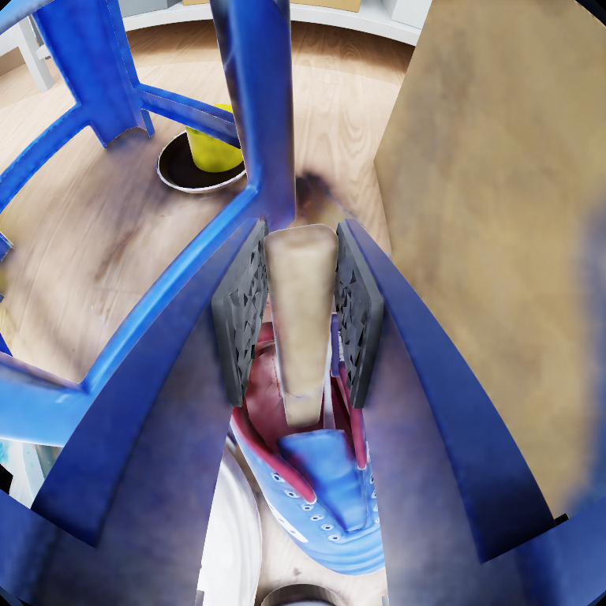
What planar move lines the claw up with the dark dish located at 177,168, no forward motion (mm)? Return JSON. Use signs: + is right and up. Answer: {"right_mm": -139, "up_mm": 25}
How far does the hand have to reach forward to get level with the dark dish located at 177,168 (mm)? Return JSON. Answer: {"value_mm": 221}
